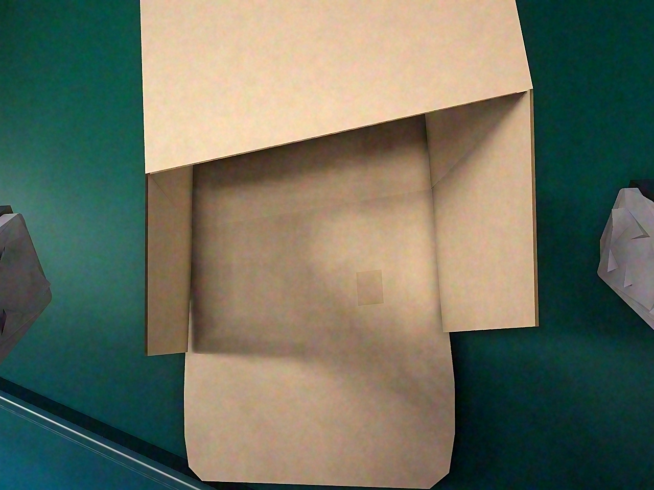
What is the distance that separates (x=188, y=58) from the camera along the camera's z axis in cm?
8.8

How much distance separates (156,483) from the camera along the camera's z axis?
11.5cm

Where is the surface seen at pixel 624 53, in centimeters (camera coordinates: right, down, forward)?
(6.4, -4.1, 10.2)

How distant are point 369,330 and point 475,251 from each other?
33 mm

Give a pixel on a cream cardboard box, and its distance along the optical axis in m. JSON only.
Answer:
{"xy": [353, 267], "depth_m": 0.111}

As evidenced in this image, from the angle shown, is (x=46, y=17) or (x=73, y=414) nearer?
(x=73, y=414)

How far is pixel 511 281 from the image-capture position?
70 millimetres

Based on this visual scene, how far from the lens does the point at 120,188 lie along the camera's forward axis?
14.4 centimetres

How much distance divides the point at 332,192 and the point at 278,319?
3.4 centimetres

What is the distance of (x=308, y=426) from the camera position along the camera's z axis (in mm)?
104

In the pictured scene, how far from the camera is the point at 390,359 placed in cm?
10.2

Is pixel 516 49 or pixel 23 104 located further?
pixel 23 104

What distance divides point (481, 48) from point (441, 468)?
75mm

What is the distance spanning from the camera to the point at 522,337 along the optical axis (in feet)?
0.325

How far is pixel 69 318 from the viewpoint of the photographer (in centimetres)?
14.2

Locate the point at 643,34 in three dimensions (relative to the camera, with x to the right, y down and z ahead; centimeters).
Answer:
(6.7, -4.5, 10.1)

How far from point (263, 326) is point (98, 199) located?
0.234 ft

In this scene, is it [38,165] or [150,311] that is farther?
[38,165]
